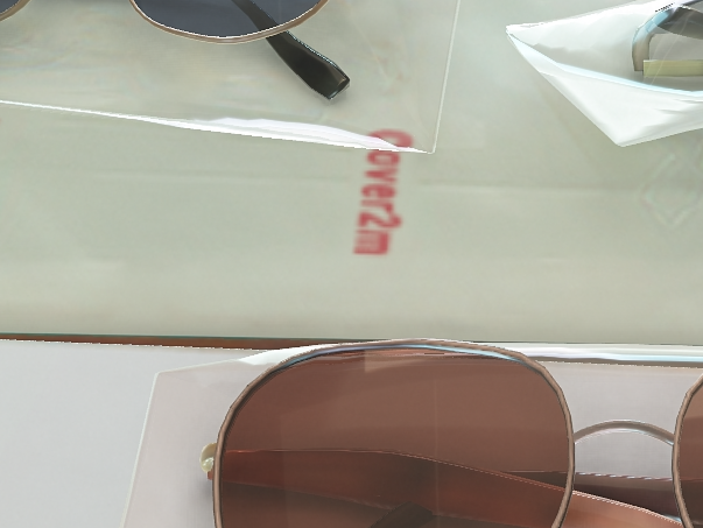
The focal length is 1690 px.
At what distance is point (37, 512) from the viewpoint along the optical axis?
301 mm

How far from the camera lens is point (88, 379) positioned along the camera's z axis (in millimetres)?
322

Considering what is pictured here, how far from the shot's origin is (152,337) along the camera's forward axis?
0.334m

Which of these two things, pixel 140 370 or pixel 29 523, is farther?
pixel 140 370

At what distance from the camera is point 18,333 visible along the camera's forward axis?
33.5cm

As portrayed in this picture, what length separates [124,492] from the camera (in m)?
0.303

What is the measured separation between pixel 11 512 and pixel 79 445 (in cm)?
1.8

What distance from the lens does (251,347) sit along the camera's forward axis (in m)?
0.331

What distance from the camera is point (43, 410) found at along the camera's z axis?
0.317 m

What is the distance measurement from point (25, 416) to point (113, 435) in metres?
0.018

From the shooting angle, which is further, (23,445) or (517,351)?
(23,445)

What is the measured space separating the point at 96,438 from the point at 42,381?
0.060ft

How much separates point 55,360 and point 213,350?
3.0 centimetres

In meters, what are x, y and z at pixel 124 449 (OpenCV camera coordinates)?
(-0.042, 0.034, 0.310)

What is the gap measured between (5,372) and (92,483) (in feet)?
0.108

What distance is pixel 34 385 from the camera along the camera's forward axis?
321 mm

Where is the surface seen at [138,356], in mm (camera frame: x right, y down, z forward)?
(-41, 18, 326)

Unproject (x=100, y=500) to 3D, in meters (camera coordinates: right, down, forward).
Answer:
(-0.045, 0.042, 0.302)

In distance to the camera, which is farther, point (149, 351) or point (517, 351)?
point (149, 351)

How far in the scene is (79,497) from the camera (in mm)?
303
